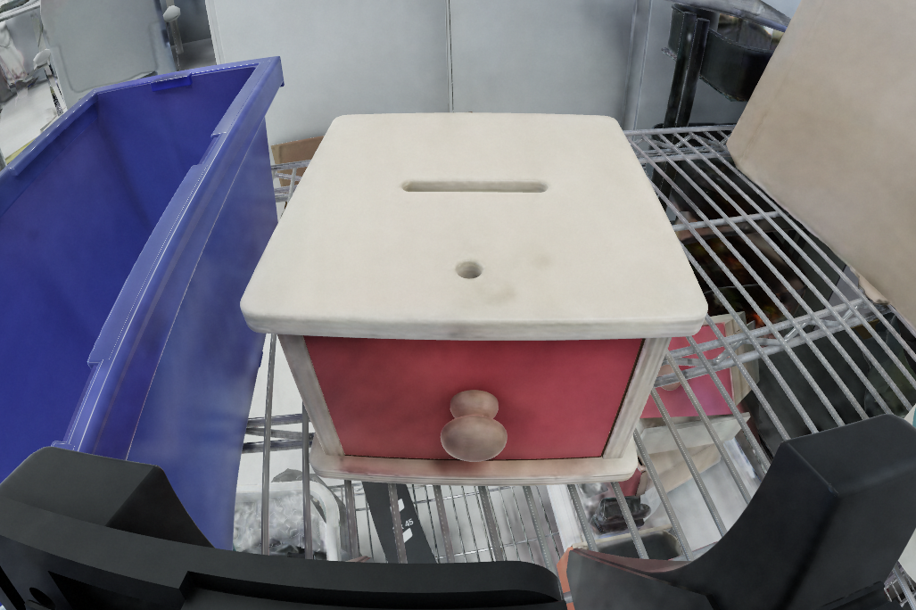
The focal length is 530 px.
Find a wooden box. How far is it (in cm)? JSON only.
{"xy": [546, 303], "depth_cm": 15.6}
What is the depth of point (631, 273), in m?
0.166
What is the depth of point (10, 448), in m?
0.163
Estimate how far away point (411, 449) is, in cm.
21.4
